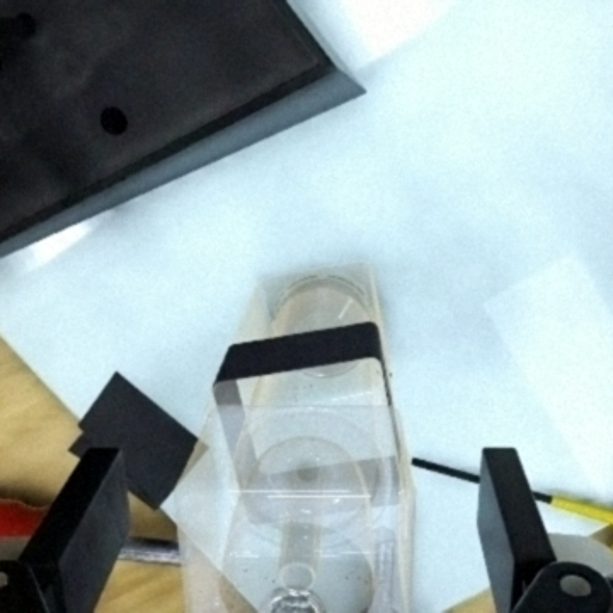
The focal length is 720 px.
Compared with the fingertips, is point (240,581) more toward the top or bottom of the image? Bottom
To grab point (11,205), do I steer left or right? Left
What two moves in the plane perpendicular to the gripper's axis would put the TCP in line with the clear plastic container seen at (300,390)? Left by 0.002 meters, up by 0.012 meters
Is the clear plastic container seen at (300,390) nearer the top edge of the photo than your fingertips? Yes
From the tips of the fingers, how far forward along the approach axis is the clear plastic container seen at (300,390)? 0.013 meters
